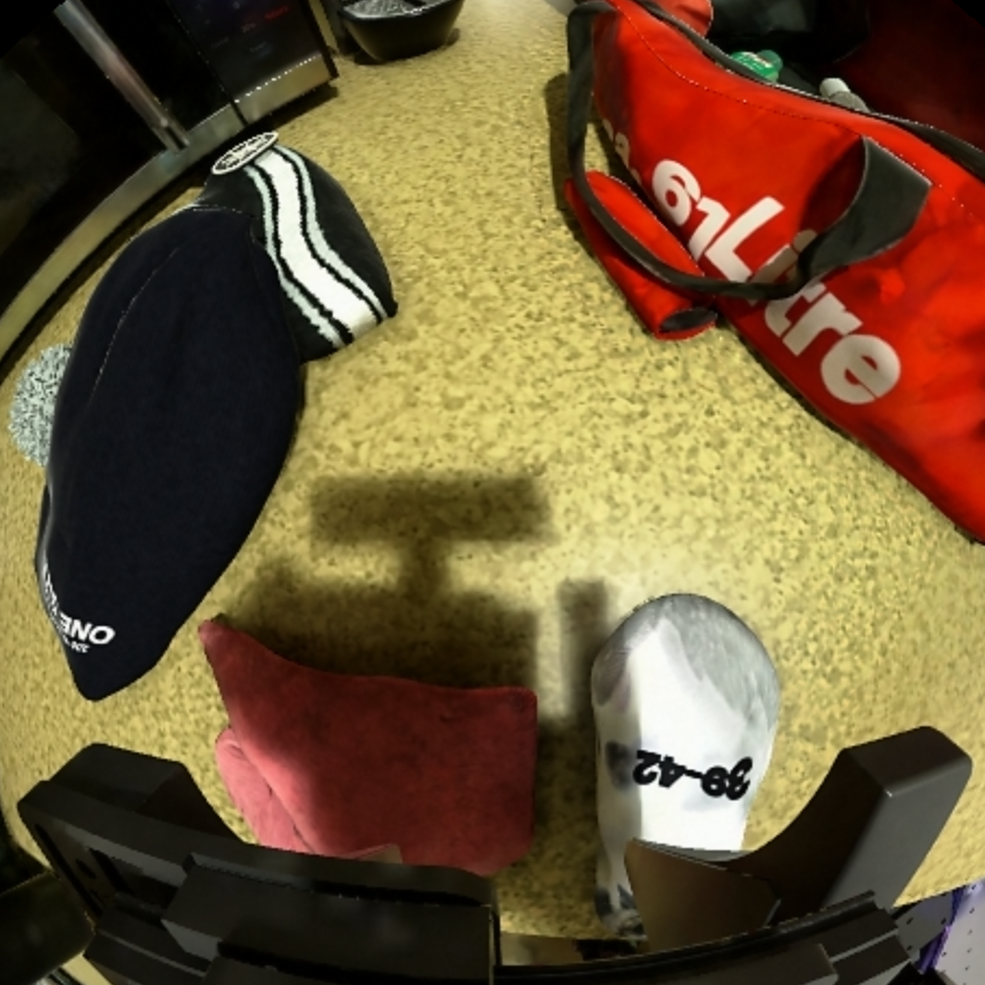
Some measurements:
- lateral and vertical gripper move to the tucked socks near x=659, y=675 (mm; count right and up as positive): (57, 40)
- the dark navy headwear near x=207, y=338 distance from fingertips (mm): 233
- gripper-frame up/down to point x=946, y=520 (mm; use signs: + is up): 99
